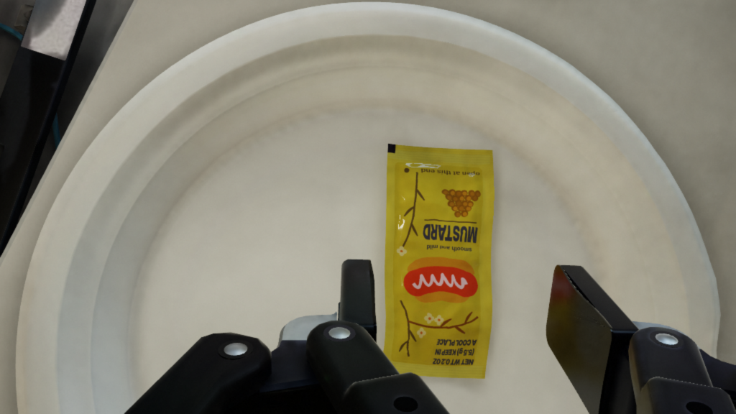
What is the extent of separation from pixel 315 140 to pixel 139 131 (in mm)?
60

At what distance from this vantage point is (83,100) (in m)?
0.24

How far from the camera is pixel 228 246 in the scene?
0.23m

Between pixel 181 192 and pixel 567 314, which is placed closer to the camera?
pixel 567 314

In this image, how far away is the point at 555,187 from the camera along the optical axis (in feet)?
0.80

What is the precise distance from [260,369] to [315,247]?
121 mm

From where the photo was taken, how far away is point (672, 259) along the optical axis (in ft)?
0.73

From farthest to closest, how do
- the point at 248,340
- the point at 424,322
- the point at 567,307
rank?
the point at 424,322 > the point at 567,307 > the point at 248,340

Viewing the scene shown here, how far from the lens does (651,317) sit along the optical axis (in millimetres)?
224

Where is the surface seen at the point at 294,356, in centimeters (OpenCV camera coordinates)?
(-1.4, 2.8, 12.5)

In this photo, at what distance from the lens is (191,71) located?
21.9 centimetres

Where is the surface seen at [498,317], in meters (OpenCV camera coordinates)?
(0.046, 0.039, 0.234)

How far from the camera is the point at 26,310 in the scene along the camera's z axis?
0.20 meters

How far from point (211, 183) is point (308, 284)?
49mm

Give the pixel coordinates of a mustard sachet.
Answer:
[439, 192]

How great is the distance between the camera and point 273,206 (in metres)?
0.23

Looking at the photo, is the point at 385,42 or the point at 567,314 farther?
the point at 385,42

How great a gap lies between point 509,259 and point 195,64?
0.13 meters
